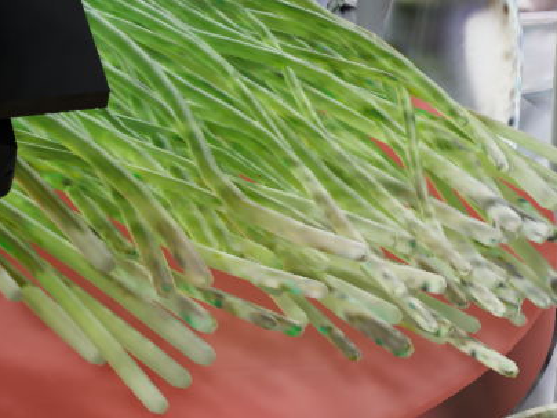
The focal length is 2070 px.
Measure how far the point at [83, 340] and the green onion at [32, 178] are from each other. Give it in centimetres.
5.0 centimetres
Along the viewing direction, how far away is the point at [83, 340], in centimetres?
54.1 centimetres
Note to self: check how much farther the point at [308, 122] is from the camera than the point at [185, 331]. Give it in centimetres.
9.9 centimetres
